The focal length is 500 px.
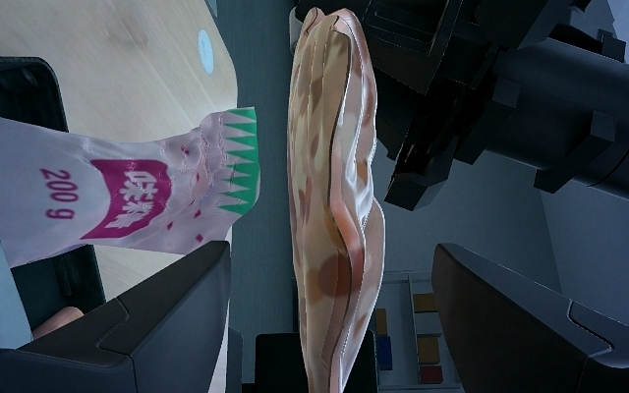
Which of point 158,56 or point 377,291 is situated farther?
point 158,56

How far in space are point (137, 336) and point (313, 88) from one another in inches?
2.40

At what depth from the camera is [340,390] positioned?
113 millimetres

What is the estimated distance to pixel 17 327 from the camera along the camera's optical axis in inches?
5.90

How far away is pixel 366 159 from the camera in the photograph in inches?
4.35

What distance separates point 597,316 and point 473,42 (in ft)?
0.474

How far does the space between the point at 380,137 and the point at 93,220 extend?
0.667 ft

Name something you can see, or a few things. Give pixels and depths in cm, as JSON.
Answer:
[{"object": "brown spotted packet", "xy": [327, 70], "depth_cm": 8.8}]

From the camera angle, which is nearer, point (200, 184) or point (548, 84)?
point (548, 84)

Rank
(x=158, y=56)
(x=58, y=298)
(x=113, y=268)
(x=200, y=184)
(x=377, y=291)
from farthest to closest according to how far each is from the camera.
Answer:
(x=158, y=56) > (x=113, y=268) > (x=58, y=298) > (x=200, y=184) > (x=377, y=291)

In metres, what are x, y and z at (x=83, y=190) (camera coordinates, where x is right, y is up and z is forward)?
(-0.152, 0.004, 0.332)

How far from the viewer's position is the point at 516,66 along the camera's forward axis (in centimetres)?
21.1

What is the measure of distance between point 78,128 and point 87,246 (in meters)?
0.130

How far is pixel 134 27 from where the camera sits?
0.623 m

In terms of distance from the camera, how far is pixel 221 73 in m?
0.990

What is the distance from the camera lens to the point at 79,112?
490 mm

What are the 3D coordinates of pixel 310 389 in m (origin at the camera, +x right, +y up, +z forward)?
(-0.001, -0.046, 0.120)

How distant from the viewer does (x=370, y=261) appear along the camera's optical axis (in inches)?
4.88
